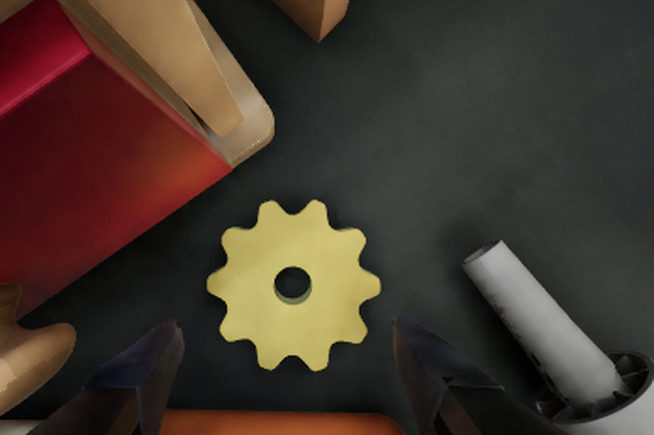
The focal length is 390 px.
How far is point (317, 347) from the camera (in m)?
0.119
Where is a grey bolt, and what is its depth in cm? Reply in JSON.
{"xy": [605, 403], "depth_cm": 10.2}
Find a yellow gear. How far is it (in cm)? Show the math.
Position in the image: (260, 259)
Endpoints: (207, 285), (379, 285)
Size in pixels = 379 - 207 = 172 px
Physical size ~ 5.3 cm
Depth = focal length * physical size / size in pixels = 390 * 5.3 / 172 = 12.0 cm
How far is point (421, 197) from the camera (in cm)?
12.9
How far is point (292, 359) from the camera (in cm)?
12.9
